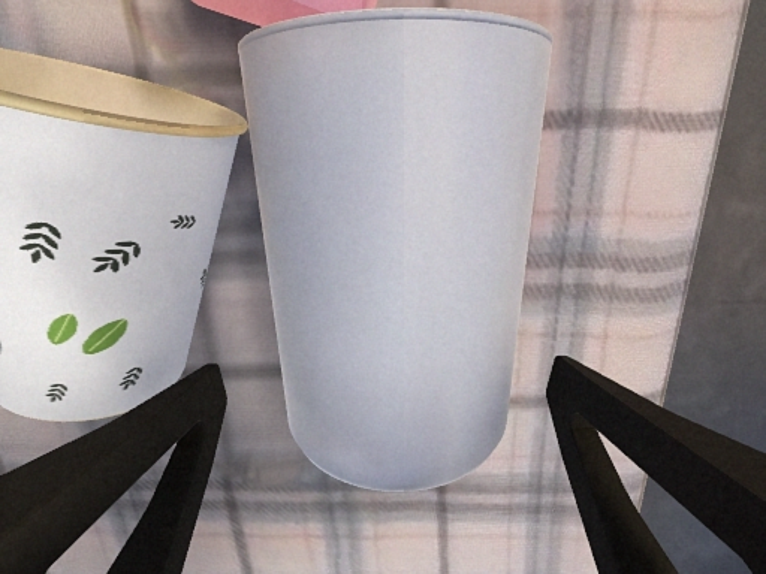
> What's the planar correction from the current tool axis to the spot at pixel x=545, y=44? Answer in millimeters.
It's 31 millimeters right and 79 millimeters up.
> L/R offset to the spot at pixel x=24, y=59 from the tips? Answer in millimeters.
About 98 millimeters left.
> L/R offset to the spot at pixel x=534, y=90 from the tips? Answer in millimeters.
About 29 millimeters right.
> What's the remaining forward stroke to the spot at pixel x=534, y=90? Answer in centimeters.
Around 0.5 centimeters forward.
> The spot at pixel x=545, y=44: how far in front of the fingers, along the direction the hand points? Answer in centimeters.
About 0.9 centimeters along the axis.
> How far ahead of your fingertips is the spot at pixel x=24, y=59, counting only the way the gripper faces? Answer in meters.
Estimated 0.046 meters.
